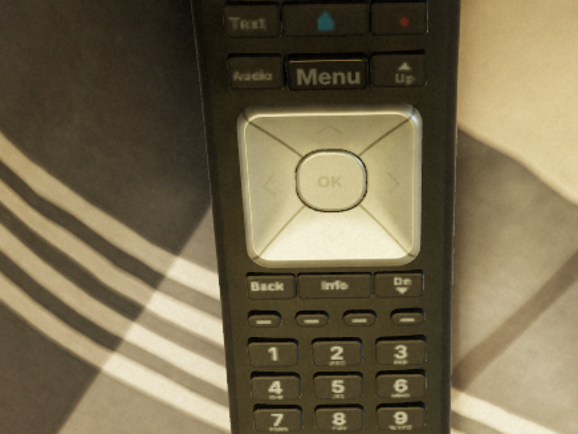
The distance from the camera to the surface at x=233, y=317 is 25 centimetres.
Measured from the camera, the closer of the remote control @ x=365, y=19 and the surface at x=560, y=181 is the remote control @ x=365, y=19.
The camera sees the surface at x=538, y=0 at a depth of 23 centimetres.
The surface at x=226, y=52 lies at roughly 21 centimetres from the camera.
